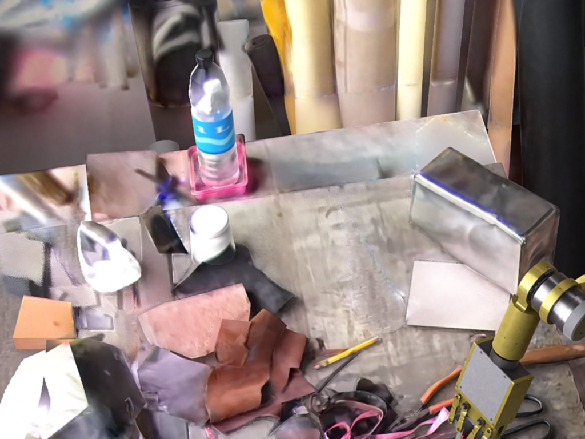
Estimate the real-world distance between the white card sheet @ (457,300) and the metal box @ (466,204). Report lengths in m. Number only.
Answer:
0.17
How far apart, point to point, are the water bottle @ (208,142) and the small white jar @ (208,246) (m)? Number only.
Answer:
0.22
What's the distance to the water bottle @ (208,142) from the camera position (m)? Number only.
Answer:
2.93
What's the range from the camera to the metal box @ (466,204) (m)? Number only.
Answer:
2.70
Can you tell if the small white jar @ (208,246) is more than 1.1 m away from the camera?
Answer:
yep
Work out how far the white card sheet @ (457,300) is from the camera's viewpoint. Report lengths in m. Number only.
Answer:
2.75
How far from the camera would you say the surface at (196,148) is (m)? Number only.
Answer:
3.07
